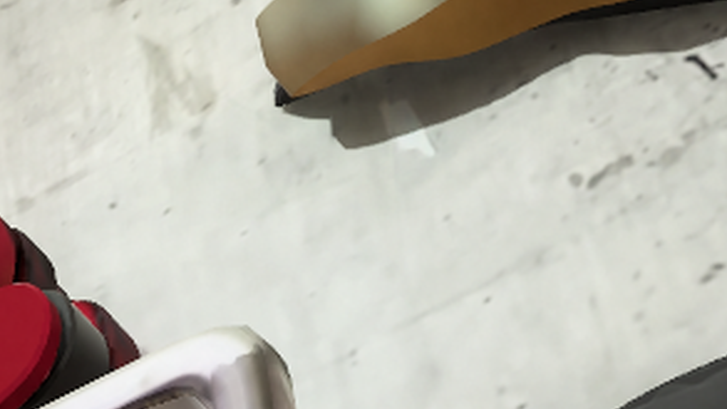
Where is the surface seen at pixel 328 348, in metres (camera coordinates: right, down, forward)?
(-0.011, 0.048, 1.005)

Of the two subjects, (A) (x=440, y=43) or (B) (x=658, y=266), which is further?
(A) (x=440, y=43)

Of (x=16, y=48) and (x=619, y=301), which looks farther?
(x=16, y=48)

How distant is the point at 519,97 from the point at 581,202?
6.5cm

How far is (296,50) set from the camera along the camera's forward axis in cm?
104.8

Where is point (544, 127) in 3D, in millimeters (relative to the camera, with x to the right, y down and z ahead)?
(61, -26, 1025)

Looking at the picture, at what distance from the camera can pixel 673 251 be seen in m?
0.954

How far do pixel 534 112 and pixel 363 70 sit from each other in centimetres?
6.7

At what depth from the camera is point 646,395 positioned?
34.49 inches

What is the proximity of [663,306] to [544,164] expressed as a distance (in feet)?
0.298

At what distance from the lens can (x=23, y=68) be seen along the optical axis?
3.953 ft

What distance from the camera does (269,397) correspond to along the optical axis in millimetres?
778

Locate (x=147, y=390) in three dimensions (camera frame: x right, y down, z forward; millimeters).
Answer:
(-57, 49, 802)

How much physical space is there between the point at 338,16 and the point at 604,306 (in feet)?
0.498

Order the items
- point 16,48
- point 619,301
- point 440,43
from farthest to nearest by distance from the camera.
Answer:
point 16,48 > point 440,43 > point 619,301

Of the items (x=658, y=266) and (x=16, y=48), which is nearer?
(x=658, y=266)

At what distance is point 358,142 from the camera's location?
106.9 cm

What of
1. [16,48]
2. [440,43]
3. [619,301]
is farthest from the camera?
[16,48]

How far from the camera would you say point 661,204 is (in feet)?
3.187

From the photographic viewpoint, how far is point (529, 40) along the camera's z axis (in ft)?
3.477

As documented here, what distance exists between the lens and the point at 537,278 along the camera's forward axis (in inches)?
38.47

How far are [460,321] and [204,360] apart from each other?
197 mm
